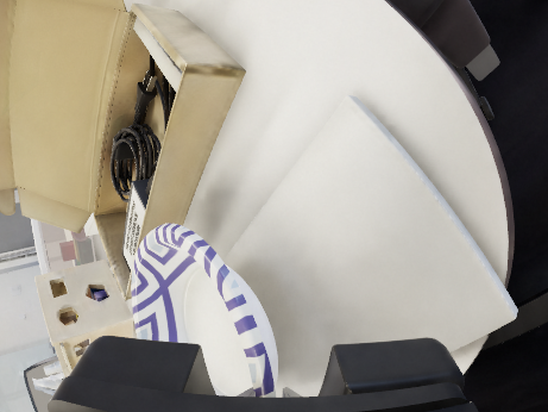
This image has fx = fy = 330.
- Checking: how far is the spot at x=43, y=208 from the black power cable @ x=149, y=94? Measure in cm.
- The distance is about 22.6 cm.
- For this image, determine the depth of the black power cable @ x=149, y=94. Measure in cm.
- Looks like 26.4 cm.
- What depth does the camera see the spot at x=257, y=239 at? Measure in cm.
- It's roughly 19.3 cm from the lens.
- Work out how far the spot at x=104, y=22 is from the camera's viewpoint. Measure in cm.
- Roughly 22.1 cm from the viewpoint.
